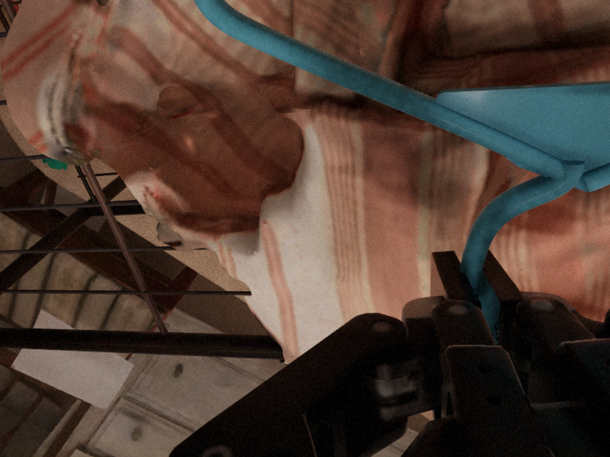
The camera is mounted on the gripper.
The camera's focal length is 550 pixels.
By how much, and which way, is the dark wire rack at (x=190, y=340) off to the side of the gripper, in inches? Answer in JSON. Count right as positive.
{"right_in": -5.0}
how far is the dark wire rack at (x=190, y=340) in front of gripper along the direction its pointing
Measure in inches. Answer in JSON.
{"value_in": 5.4}
